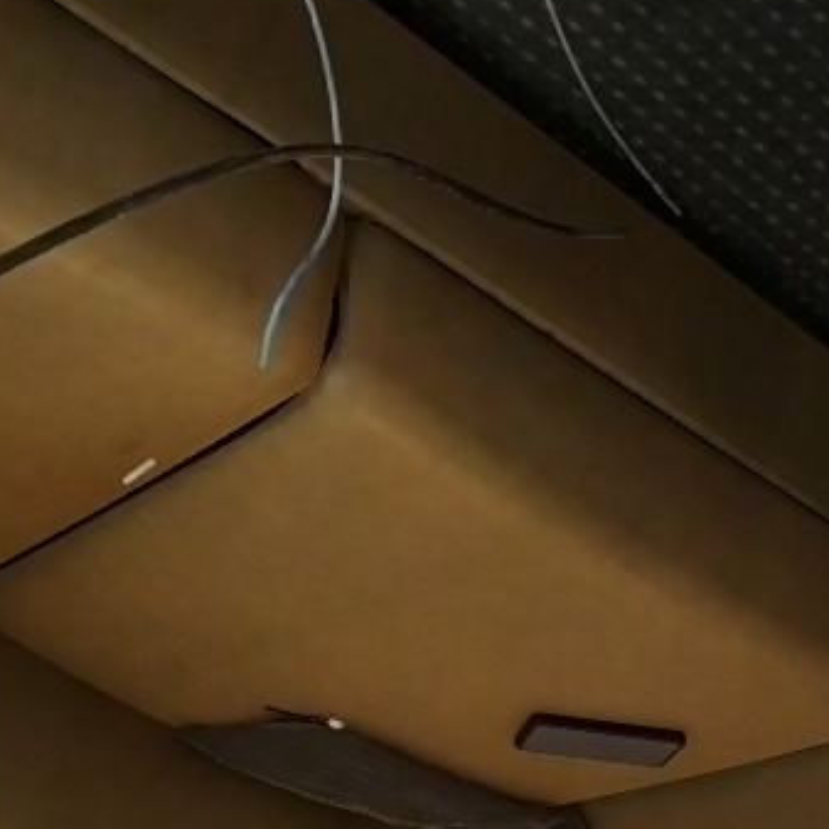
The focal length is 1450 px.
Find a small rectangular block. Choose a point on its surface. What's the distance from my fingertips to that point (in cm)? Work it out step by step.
Where the fingertips would meet: at (545, 516), depth ~ 11.3 cm
Small rectangular block: at (601, 746), depth ~ 112.5 cm
Forward = object depth - fingertip depth = 112.5 - 11.3 = 101.2 cm
Right of the fingertips ~ 11.2 cm
Down from the fingertips ~ 37.2 cm
Distance = sqrt(forward**2 + right**2 + down**2) = sqrt(101.2**2 + 11.2**2 + 37.2**2) = 108.4 cm
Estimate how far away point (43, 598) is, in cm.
110.8
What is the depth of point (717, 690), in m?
1.055
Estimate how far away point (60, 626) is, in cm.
113.0
